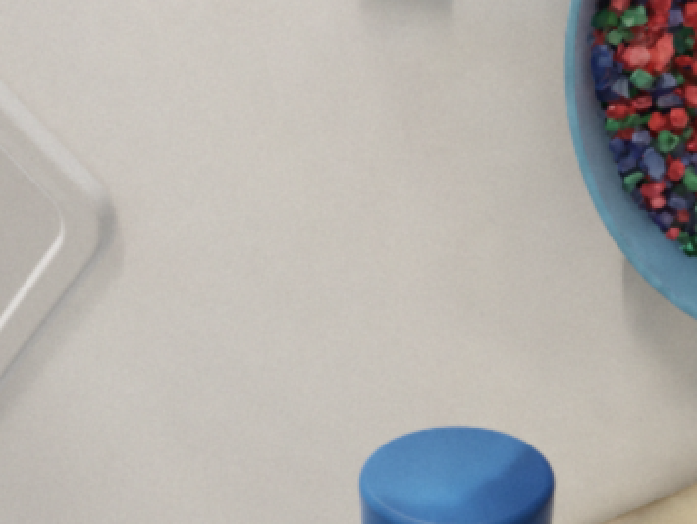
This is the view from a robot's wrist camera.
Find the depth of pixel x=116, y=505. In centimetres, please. roughly 34.8 cm
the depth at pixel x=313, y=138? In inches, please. roughly 10.7 in
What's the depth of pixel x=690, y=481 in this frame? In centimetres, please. roughly 30.6 cm
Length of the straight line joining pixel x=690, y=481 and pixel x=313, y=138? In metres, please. roughly 0.216 m
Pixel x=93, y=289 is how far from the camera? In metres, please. roughly 0.307 m
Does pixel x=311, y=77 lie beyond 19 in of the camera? no
